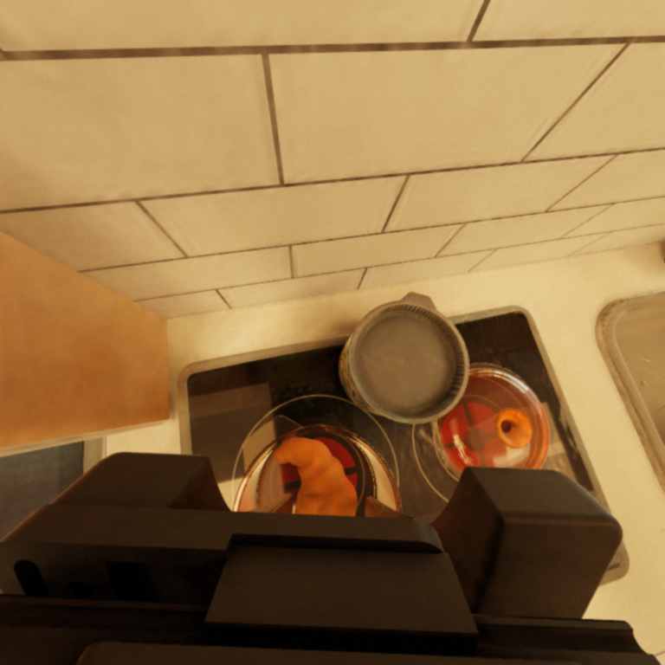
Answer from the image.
How much distance separates the camera from point (400,619)? [m] Answer in a sentence. Answer: Point (400,619) is at a depth of 0.027 metres.
How far is point (638,1) from me, looking through this camera? [m] Answer in a sentence. Answer: Point (638,1) sits 0.061 metres from the camera.
How far is point (621,115) located from point (400,619)? [m] Answer in a sentence. Answer: A straight line from point (621,115) to point (400,619) would be 0.161 metres long.
Looking at this photo, is point (512,210) farther from the camera than point (451,67)? Answer: yes
Which is nearer to the camera, would you say: point (621,115) or point (293,655)? Answer in a sentence. Answer: Measured from the camera, the closer of point (621,115) and point (293,655) is point (293,655).
What's the distance to point (149,138) from the camera position? [m] Answer in a sentence. Answer: The depth at point (149,138) is 0.068 metres.
